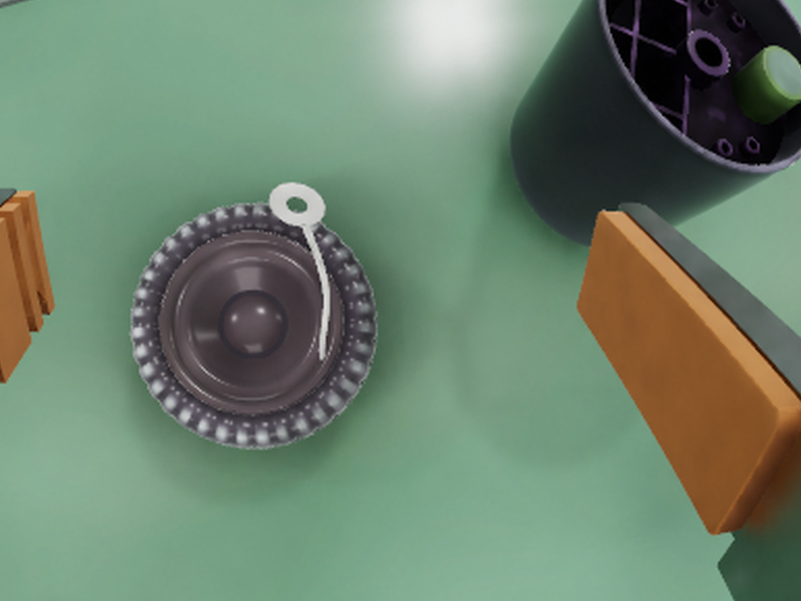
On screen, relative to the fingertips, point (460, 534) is lower.
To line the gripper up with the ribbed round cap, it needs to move 0.9 centimeters left.
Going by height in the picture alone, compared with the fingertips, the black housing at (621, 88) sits higher.
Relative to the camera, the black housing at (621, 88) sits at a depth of 10.9 centimeters.
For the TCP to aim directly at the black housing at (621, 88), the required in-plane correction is 5.9 centimeters right and 1.2 centimeters up.
